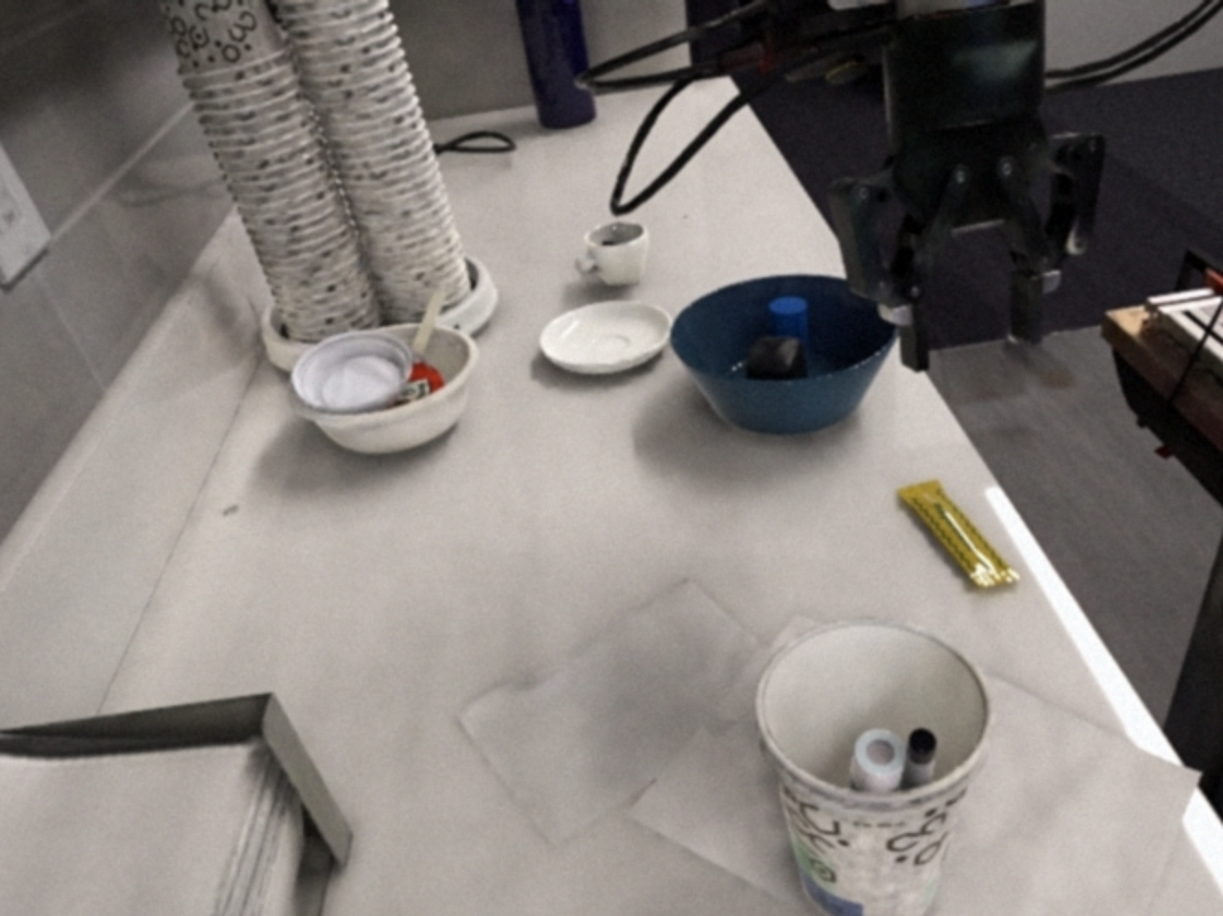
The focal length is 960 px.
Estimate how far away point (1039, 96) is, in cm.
45.1
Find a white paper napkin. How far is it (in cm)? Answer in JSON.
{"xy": [1068, 848], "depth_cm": 44.3}
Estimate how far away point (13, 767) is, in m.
0.415
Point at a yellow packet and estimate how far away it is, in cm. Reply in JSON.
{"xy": [963, 534], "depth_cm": 61.2}
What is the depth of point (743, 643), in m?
0.569
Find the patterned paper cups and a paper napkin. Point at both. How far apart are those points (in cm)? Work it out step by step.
Patterned paper cups: at (861, 874), depth: about 38.0 cm
Paper napkin: at (645, 715), depth: about 53.4 cm
Offset across the image: about 9.7 cm
Depth offset = 53.4 - 38.0 = 15.4 cm
Distance = sqrt(offset across the image^2 + depth offset^2) = sqrt(9.7^2 + 15.4^2) = 18.2 cm
